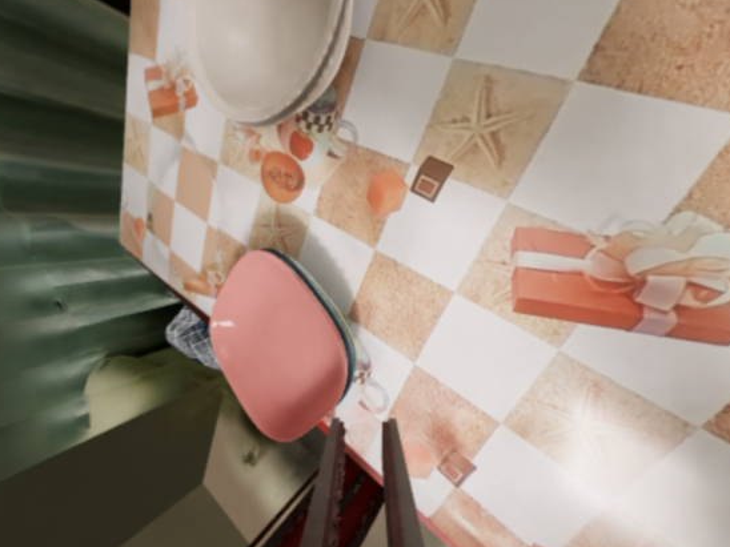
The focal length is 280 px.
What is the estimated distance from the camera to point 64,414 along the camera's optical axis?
0.87 metres

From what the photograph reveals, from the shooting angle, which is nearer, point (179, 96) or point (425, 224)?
point (425, 224)

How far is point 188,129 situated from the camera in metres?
0.31

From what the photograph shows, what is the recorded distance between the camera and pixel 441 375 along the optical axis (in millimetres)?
202

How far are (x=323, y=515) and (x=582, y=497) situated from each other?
0.592 ft

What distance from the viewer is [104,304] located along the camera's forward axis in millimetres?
763

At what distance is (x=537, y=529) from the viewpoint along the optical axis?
18.2 centimetres

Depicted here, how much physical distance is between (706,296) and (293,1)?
0.999 feet

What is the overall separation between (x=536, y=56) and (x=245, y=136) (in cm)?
23.5

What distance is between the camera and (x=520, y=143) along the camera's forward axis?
16.1cm

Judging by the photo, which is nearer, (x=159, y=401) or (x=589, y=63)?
(x=589, y=63)

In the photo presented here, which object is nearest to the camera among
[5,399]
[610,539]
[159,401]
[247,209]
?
[610,539]

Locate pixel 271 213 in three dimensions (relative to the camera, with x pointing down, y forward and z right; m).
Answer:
(-0.055, 0.267, -0.088)

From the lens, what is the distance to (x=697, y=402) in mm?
136

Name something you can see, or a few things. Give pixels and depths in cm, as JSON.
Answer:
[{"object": "pink square bowl", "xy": [256, 313], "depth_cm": 27.5}]

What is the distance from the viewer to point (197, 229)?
0.33 metres

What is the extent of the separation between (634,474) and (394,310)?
16.5 centimetres

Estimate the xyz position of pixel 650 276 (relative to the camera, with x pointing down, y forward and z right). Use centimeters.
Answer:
(0.2, 14.0, 14.3)
